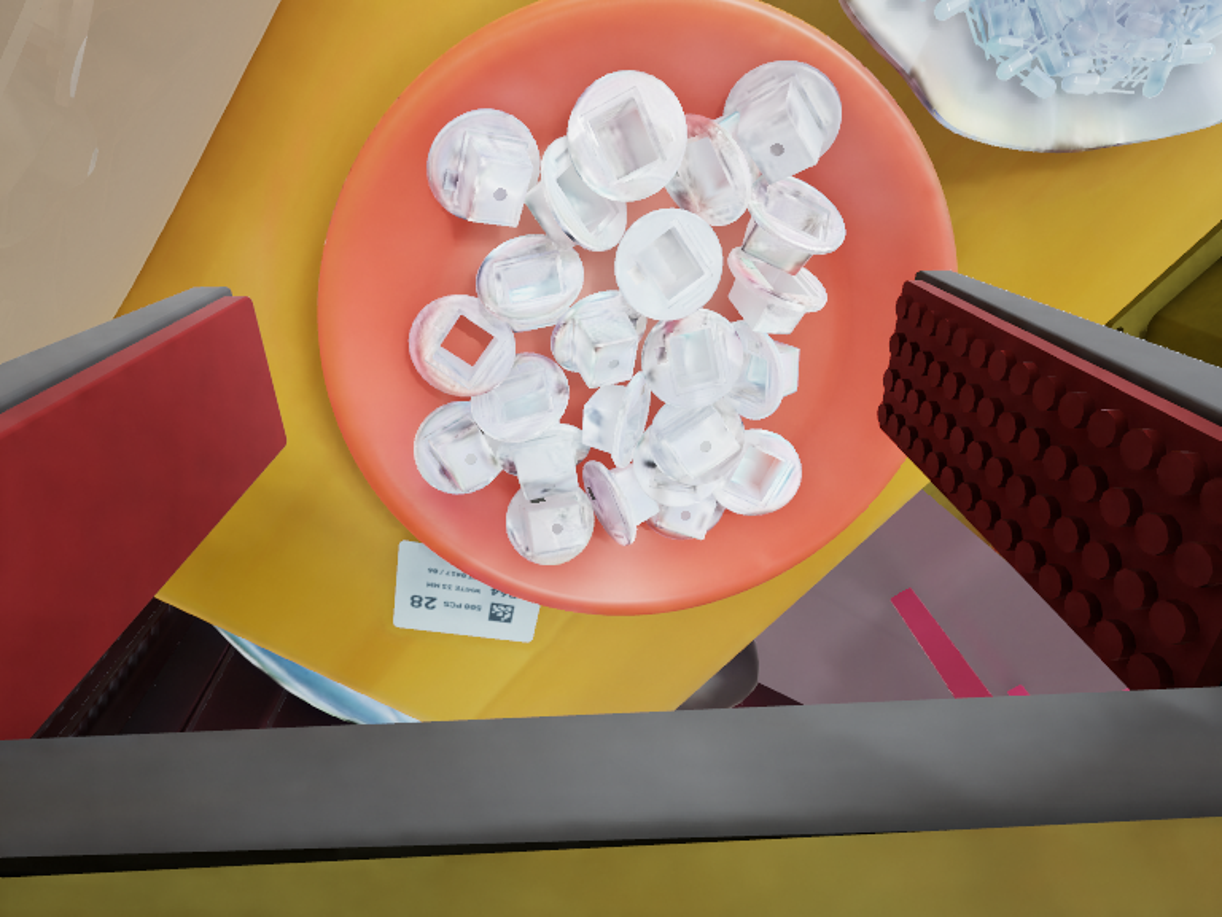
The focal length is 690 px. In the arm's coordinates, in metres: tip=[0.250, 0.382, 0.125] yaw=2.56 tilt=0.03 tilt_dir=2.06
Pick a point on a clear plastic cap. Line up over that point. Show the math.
Clear plastic cap: at (780, 109)
Where the gripper would land: (569, 230)
Offset right in the image ≈ 0.057 m
Offset up in the image ≈ 0.029 m
Image right, in the arm's axes = (cos(yaw), sin(yaw)) = (cos(2.56), sin(2.56)) = (-0.836, 0.549)
Image up, in the arm's axes = (-sin(yaw), cos(yaw)) = (-0.549, -0.836)
Move = offset right · image right + offset up · image up = 0.057 · (-0.836, 0.549) + 0.029 · (-0.549, -0.836) = (-0.064, 0.007) m
New position = tip + move = (0.250, 0.382) + (-0.064, 0.007) = (0.186, 0.389) m
Length of the move = √((-0.064)² + 0.007²) = 0.064 m
Lined up already (within 0.02 m)? 0.064 ≥ 0.02, so no
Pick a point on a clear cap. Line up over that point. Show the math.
Clear cap: at (610, 424)
Where the gripper would land: (569, 230)
Offset right in the image ≈ 0.011 m
Offset up in the image ≈ -0.062 m
Image right, in the arm's axes = (cos(yaw), sin(yaw)) = (cos(2.56), sin(2.56)) = (-0.836, 0.549)
Image up, in the arm's axes = (-sin(yaw), cos(yaw)) = (-0.549, -0.836)
Move = offset right · image right + offset up · image up = 0.011 · (-0.836, 0.549) + (-0.062) · (-0.549, -0.836) = (0.025, 0.058) m
New position = tip + move = (0.250, 0.382) + (0.025, 0.058) = (0.275, 0.440) m
Length of the move = √(0.025² + 0.058²) = 0.063 m
Lined up already (within 0.02 m)? 0.063 ≥ 0.02, so no
